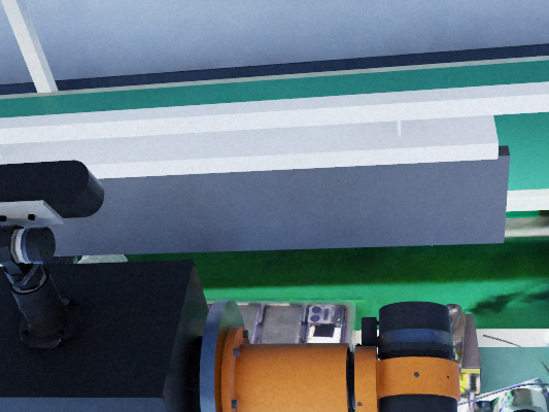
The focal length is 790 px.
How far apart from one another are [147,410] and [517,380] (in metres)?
0.991

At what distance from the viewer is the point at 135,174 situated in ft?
3.527

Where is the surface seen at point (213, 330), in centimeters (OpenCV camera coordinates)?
(-6.1, 12.5, 78.9)

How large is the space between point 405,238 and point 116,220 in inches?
16.32

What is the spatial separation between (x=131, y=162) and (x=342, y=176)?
28.5 cm

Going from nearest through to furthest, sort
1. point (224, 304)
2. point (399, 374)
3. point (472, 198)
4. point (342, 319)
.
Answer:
1. point (399, 374)
2. point (224, 304)
3. point (472, 198)
4. point (342, 319)

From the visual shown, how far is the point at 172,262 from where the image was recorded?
85.6 centimetres

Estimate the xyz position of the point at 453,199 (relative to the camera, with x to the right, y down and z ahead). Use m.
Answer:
(0.238, -0.009, 1.051)

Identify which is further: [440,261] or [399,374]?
[440,261]

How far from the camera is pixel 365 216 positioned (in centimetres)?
108.7

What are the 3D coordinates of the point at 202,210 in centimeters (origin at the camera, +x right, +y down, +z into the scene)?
(-10.2, 0.7, 110.9)

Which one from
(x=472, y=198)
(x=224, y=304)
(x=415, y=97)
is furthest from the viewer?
(x=472, y=198)

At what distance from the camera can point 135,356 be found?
76.3 cm

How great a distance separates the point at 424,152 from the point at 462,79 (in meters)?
0.624

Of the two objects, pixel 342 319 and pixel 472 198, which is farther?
pixel 342 319

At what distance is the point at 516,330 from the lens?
1614 millimetres

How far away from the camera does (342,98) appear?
39.51 inches

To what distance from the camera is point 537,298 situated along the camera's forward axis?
5.500 ft

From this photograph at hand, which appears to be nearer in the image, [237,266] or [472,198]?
[472,198]

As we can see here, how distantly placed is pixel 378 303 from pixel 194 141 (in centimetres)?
79.1

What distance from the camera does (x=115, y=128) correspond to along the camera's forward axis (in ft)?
3.432

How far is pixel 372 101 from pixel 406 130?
0.071 m

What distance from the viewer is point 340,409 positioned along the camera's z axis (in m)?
0.787
